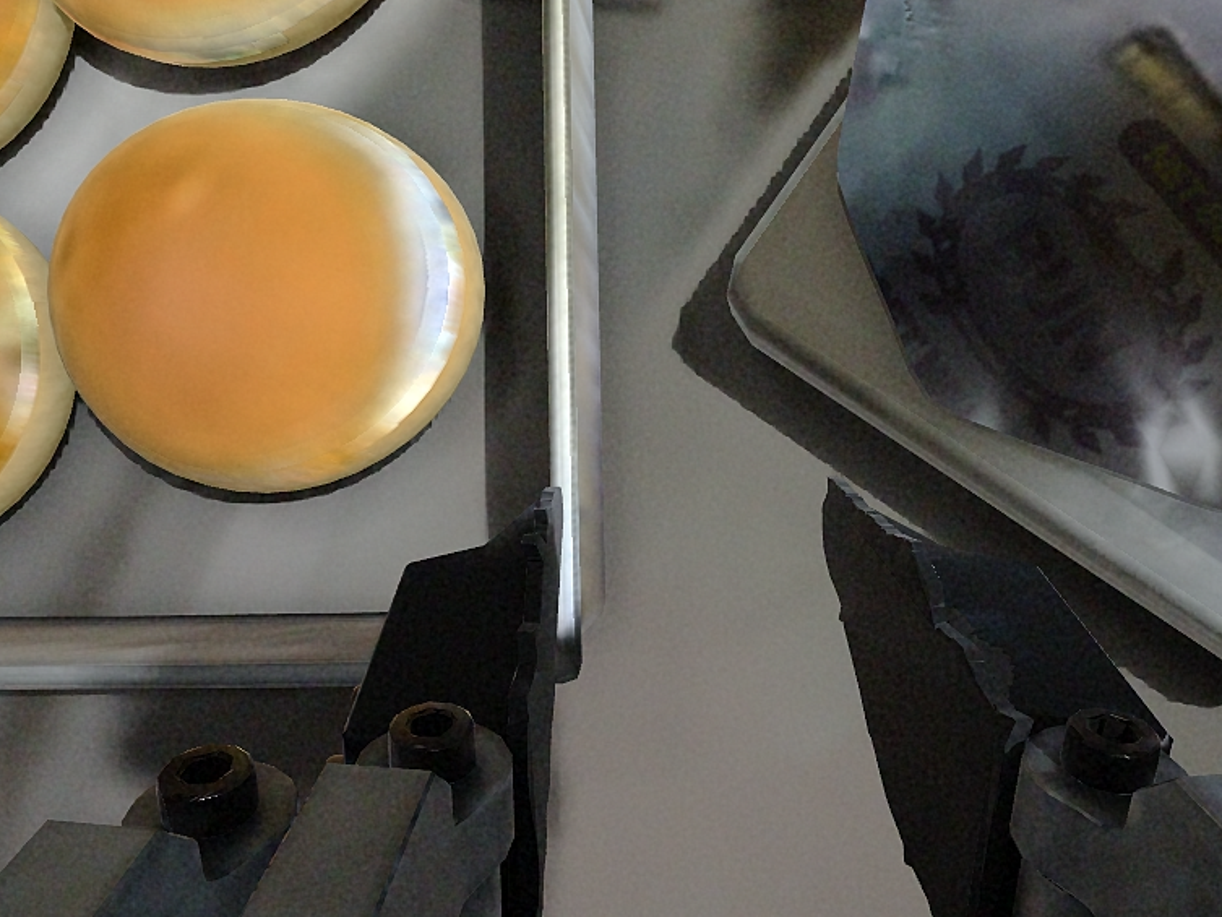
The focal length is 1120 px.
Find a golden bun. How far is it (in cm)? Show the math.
Position in the image: (266, 258)
Edge pixels: (47, 296), (484, 296)
Size in the image = 484 − 47 = 437 px
Real size ≈ 11.0 cm
Distance = focal length × real size ÷ size in the image = 1120 × 11.0 ÷ 437 = 28.2 cm
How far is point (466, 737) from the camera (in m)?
0.068
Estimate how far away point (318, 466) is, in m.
0.274
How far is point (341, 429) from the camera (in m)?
0.267
